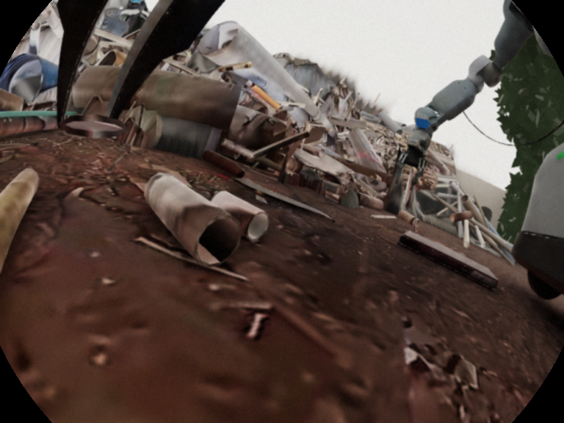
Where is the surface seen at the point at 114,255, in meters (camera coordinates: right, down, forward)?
(-0.072, 0.019, 0.072)

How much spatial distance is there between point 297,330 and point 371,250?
155 mm

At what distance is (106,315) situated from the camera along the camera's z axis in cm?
4.5

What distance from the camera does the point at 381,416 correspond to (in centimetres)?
3.7

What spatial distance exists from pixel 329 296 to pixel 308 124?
0.69 m

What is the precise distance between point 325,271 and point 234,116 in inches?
17.46

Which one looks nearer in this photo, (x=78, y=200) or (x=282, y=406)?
(x=282, y=406)

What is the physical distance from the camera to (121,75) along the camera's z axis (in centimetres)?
4.1

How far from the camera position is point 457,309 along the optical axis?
4.40 inches

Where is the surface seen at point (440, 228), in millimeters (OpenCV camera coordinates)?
(1000, 104, 1096)

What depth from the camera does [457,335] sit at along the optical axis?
0.08 m

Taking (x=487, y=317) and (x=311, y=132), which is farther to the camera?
(x=311, y=132)

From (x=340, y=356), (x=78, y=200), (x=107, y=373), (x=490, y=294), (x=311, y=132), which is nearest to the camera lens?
(x=107, y=373)

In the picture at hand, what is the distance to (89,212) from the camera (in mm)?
94

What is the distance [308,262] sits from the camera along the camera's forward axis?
134 mm

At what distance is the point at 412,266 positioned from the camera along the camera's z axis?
18.8 centimetres

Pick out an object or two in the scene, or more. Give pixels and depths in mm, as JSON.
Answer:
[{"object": "flat rectangular slab", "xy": [479, 275], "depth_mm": 183}]

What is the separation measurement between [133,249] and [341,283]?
0.11 m
